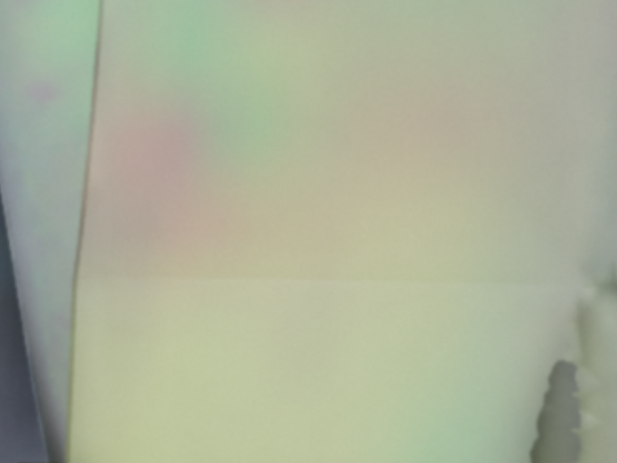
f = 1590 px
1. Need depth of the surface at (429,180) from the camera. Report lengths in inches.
5.7 in.
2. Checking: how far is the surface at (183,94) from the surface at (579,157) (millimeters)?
38 mm.
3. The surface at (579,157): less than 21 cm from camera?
Yes.
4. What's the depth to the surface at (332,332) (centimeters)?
14.0 cm.
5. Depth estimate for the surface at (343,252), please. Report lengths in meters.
0.141 m.
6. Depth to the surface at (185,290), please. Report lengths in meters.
0.142 m.
